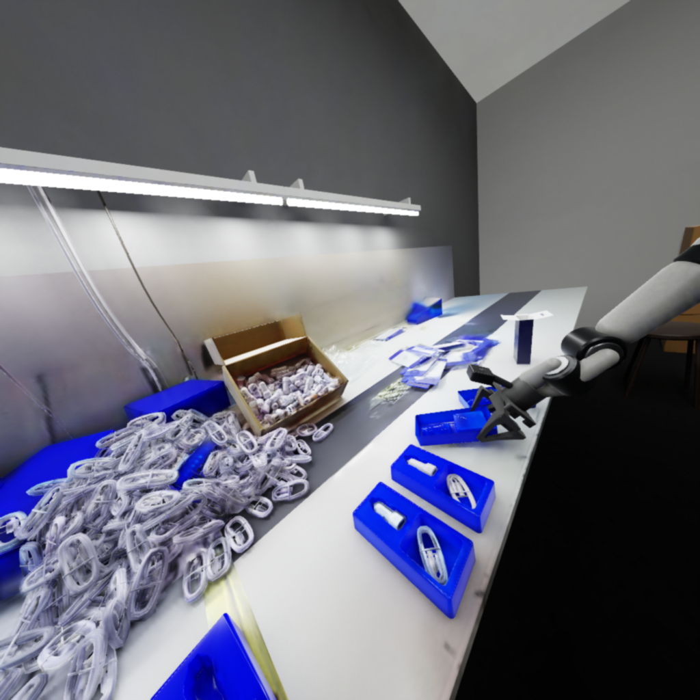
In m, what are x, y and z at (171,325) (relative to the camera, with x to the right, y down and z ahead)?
(-0.611, -0.083, 0.756)

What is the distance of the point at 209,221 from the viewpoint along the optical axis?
2.667ft

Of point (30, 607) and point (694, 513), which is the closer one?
point (30, 607)

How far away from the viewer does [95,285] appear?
608 millimetres

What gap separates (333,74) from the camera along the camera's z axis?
115.1cm

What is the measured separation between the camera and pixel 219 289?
33.50 inches

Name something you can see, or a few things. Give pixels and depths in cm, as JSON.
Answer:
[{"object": "blue tray", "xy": [468, 425], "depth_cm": 48.6}]

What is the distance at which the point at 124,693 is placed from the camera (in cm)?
25.1

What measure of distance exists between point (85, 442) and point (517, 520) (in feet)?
5.026

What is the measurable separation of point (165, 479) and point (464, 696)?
0.975 metres

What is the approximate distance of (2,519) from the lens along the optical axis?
1.268 ft

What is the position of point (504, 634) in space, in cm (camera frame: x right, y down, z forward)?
(47.8, 87.9, 68.1)

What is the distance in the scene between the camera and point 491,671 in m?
0.625

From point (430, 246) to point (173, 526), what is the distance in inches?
92.17

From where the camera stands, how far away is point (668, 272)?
318 millimetres

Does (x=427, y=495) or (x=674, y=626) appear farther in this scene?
(x=674, y=626)

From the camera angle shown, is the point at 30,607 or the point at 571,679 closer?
the point at 30,607

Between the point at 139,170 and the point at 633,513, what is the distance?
208.8 cm
